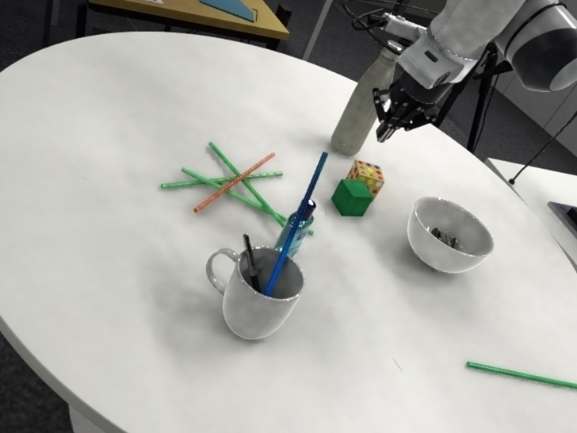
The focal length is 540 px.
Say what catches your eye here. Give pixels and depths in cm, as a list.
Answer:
- blue straw (310, 190): 70.8 cm
- grey metal bottle (352, 140): 114.5 cm
- green block (345, 198): 98.8 cm
- white bowl (470, 230): 101.3 cm

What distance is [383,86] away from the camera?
3.525ft

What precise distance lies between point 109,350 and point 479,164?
3.560 feet

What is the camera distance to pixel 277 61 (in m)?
1.44

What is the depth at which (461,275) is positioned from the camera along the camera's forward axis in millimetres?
996

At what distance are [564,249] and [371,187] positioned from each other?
1.642 ft

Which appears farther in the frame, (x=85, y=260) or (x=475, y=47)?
(x=475, y=47)

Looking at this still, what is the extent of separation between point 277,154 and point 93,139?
0.36m

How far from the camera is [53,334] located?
2.011 ft

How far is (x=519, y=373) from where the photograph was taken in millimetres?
842

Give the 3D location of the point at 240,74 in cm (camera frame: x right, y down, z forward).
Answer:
(-11.6, -34.6, 130.0)

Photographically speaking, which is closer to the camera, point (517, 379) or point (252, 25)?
point (517, 379)

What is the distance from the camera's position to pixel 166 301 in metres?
0.71

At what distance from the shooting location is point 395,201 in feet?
3.64

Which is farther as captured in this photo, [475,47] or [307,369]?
[475,47]

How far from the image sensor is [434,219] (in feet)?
3.38

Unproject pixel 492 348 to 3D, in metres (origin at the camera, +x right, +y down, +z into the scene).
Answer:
(0.323, 0.208, 0.875)

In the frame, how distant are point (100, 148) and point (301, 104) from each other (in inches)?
21.81
